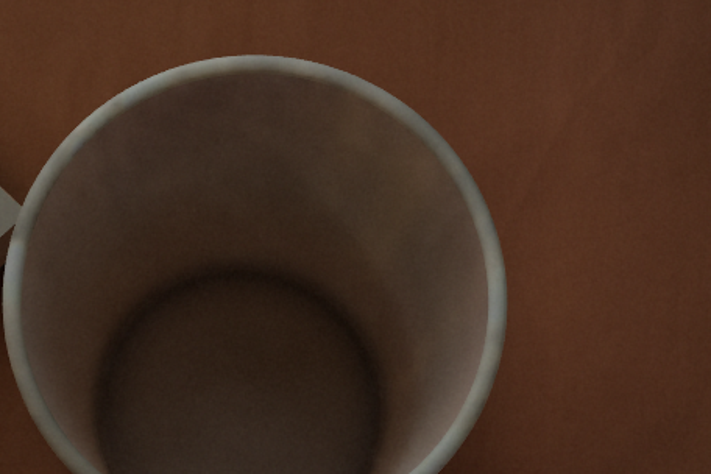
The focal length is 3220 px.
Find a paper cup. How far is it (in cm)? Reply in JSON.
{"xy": [228, 265], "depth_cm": 67.5}
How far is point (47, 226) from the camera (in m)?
0.58
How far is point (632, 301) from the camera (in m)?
0.69
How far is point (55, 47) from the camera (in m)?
0.70
